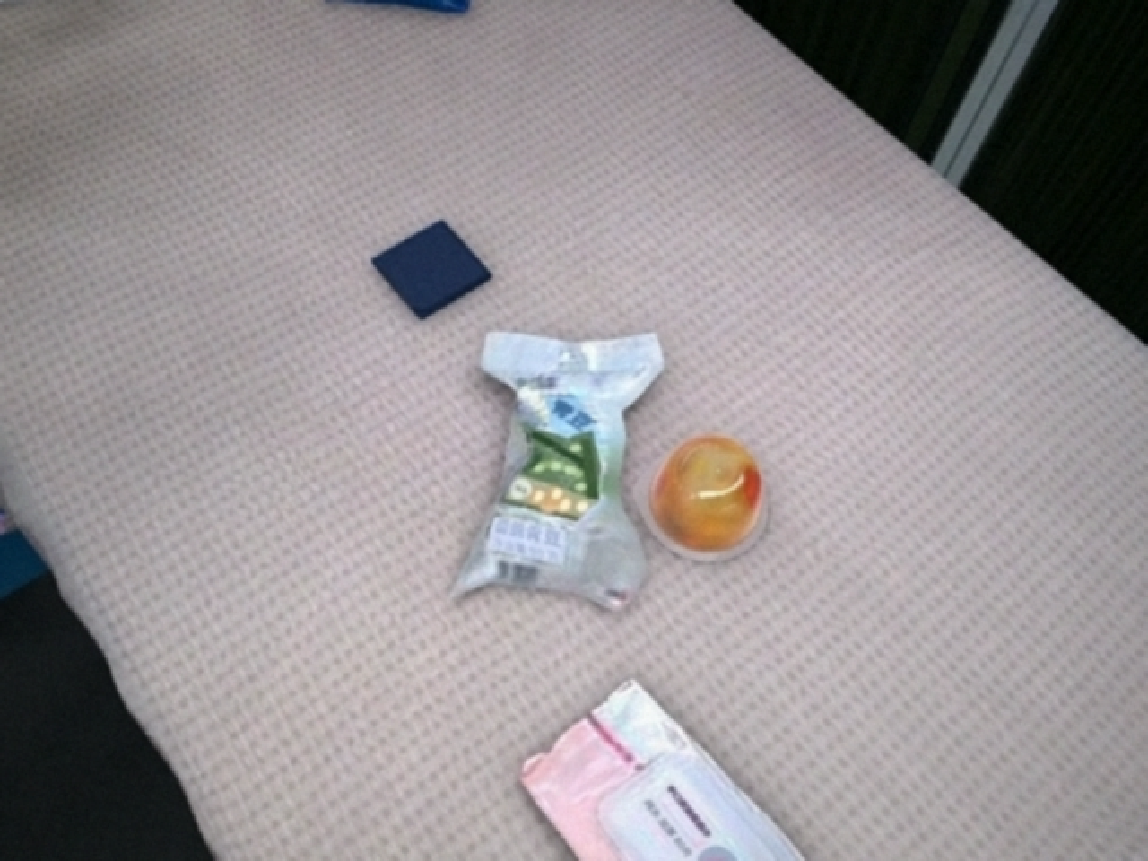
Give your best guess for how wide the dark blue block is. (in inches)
It measures about 2.6 inches.

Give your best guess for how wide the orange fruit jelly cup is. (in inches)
3.2 inches, roughly.

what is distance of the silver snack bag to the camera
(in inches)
The depth is 25.6 inches.

